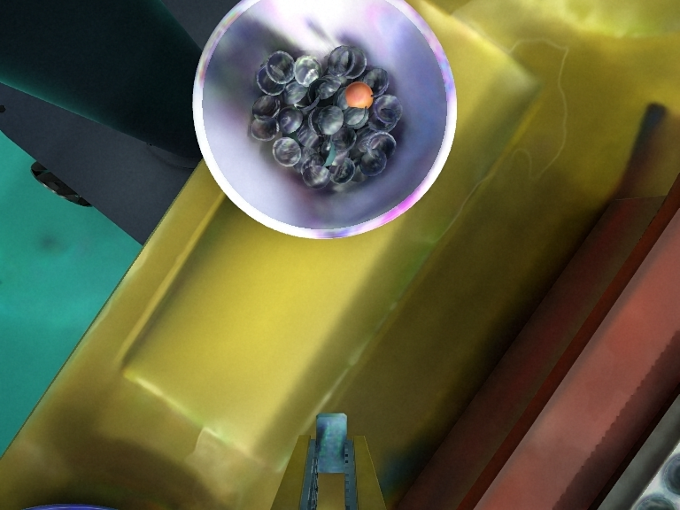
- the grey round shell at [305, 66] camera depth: 8.9 inches.
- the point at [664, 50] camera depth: 9.4 inches.
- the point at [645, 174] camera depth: 9.6 inches.
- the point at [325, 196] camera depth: 9.1 inches.
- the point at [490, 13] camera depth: 9.4 inches.
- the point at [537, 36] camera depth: 9.5 inches.
